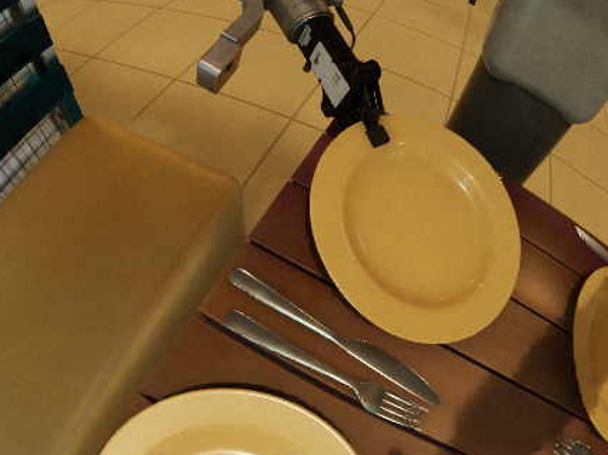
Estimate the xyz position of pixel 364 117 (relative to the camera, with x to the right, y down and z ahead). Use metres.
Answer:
(0.059, -0.105, 0.341)

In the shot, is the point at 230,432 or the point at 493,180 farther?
the point at 493,180

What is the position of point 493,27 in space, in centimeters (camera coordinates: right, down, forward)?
(23.9, -24.7, 37.2)

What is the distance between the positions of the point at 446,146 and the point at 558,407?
0.308 metres

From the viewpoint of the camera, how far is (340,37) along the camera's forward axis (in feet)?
1.104

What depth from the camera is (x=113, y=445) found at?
21.7 centimetres

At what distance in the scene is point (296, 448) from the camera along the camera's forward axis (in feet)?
0.792

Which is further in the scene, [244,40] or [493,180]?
[493,180]

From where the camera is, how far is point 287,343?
29.7 centimetres

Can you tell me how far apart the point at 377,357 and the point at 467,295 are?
0.101m

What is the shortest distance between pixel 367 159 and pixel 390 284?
0.392ft

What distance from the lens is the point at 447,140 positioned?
0.366 metres

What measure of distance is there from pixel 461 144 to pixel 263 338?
0.927 ft

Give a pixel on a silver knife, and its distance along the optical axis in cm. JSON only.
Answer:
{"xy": [286, 307], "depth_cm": 31.4}

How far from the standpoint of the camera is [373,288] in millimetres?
296

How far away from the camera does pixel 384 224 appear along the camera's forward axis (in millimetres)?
334

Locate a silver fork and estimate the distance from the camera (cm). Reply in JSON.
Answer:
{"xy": [261, 335], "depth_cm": 29.9}

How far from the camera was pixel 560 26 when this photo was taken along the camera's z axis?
0.986 ft

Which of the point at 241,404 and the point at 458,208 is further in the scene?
the point at 458,208
